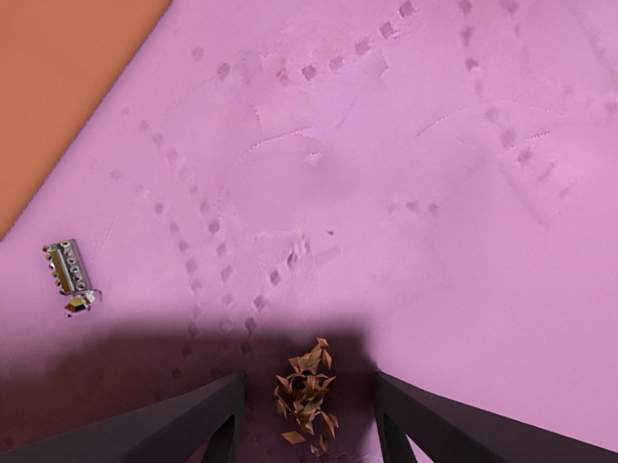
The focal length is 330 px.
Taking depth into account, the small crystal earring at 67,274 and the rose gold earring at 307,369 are 8.5 centimeters apart.
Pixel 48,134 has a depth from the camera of 9.7 centimeters.
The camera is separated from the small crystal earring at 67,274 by 10.7 centimeters.
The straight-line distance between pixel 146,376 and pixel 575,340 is 15.1 centimeters.
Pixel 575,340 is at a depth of 11.3 centimeters.
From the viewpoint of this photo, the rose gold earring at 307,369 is 10.6 centimeters away.
